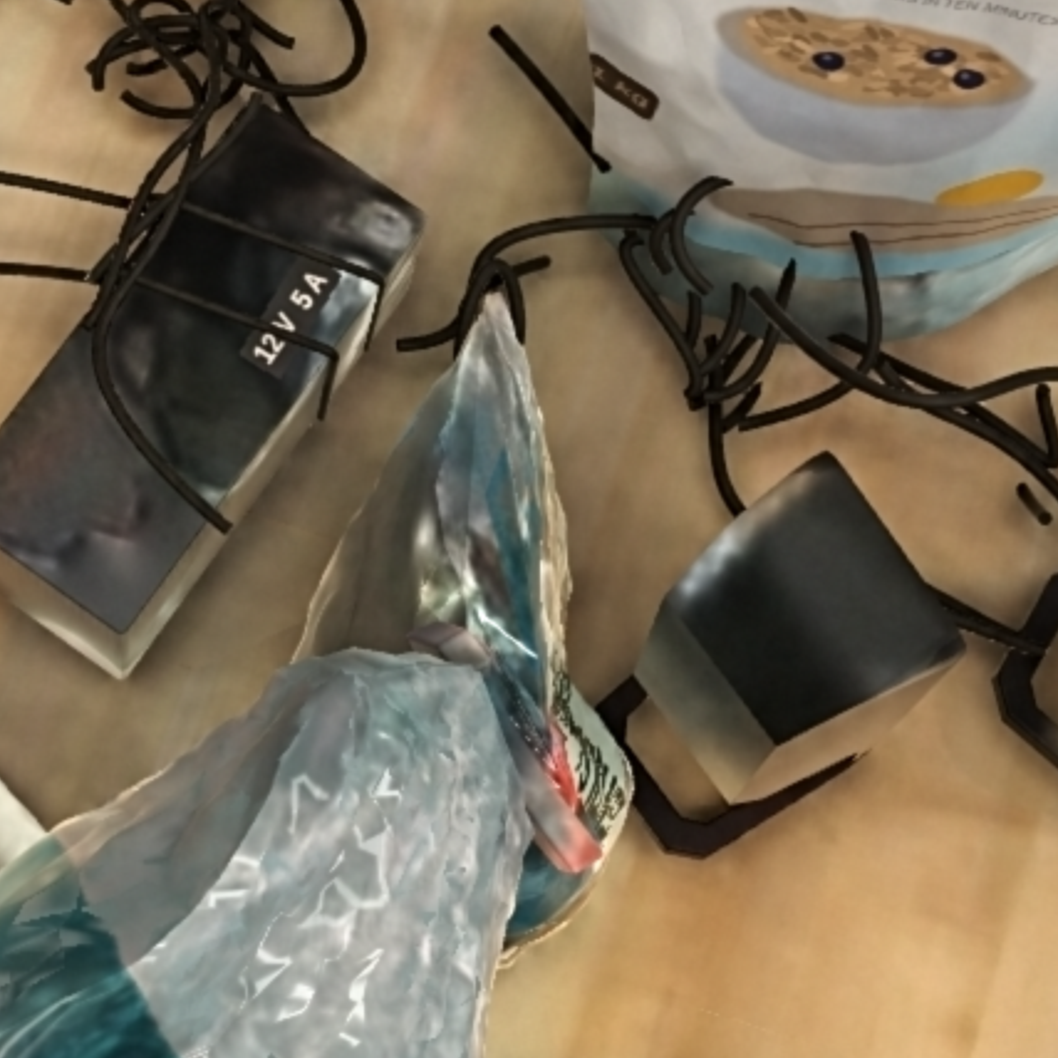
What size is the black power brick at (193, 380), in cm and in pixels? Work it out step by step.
Physical span ≈ 15.3 cm
Endpoints: (20, 607), (358, 166)
Span in pixels = √((358 - 20)² + (607 - 166)²) = 556 px
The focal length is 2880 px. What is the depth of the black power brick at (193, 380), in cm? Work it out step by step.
Depth = focal length · physical span / span in pixels = 2880 · 15.3 / 556 = 79.3 cm
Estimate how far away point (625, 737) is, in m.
0.808
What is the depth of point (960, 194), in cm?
76.2
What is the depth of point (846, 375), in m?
0.736
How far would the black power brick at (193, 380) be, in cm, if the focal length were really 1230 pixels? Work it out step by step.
Depth = focal length · physical span / span in pixels = 1230 · 15.3 / 556 = 33.8 cm
